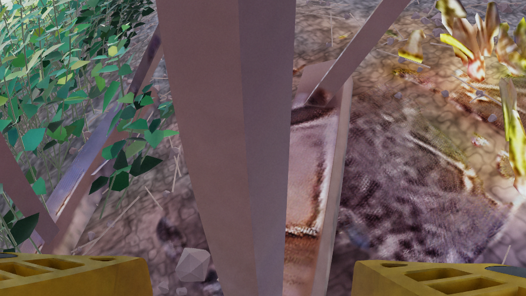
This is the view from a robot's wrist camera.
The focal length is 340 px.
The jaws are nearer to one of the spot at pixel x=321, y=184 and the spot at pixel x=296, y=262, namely the spot at pixel x=296, y=262.
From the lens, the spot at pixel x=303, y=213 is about 194mm away.
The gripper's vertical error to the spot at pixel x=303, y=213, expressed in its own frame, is 23mm down.
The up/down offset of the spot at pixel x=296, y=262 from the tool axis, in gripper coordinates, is 42mm down.
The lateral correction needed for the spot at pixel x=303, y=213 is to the right.
